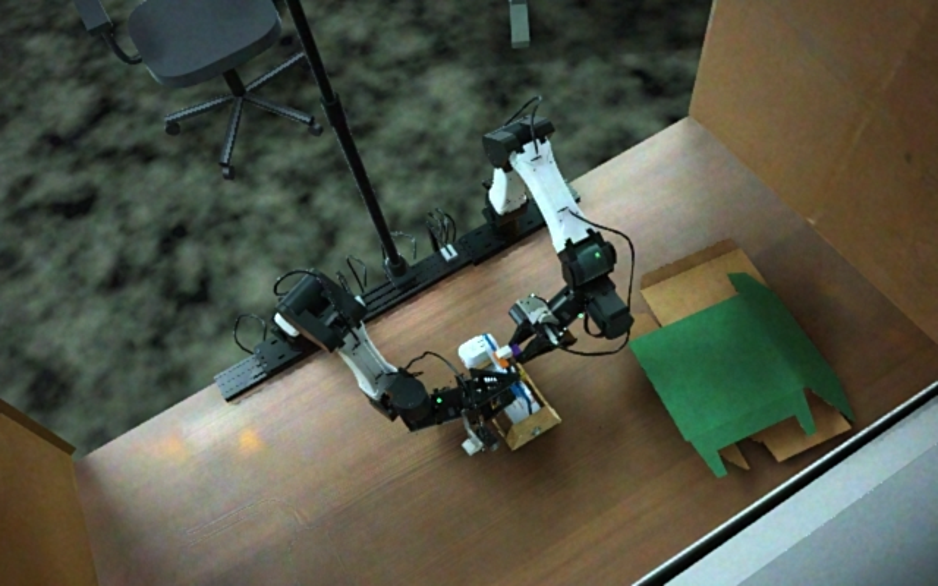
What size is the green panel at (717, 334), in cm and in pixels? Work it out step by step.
Real span ≈ 44.8 cm
Opposite edges: (674, 262), (790, 456)
Span in the image = √((790 - 674)² + (456 - 262)²) = 226 px
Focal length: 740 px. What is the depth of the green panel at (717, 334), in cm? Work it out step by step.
Depth = focal length · real span / span in the image = 740 · 44.8 / 226 = 146.7 cm
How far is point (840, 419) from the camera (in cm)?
136.4
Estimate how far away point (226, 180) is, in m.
2.796
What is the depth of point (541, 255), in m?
1.622
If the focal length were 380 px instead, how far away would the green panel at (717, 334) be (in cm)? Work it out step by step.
Depth = focal length · real span / span in the image = 380 · 44.8 / 226 = 75.3 cm
